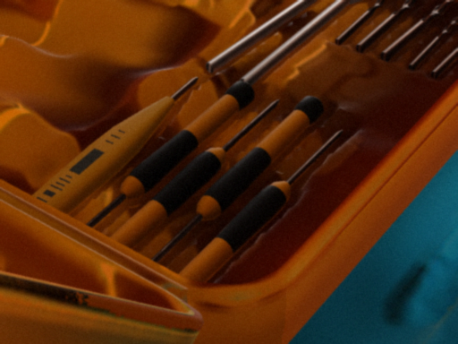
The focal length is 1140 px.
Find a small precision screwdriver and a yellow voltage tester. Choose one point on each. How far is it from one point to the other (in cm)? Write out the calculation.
Small precision screwdriver: at (214, 196), depth ≈ 44.2 cm
Yellow voltage tester: at (60, 193), depth ≈ 44.5 cm
Difference across the image ≈ 6.0 cm
Depth difference = 44.5 - 44.2 = 0.3 cm
Total distance = √(difference across the image² + depth difference²) = √(6.0² + 0.3²) = 6.0 cm
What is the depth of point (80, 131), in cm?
47.5
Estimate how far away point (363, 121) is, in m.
0.477
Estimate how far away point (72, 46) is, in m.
0.532
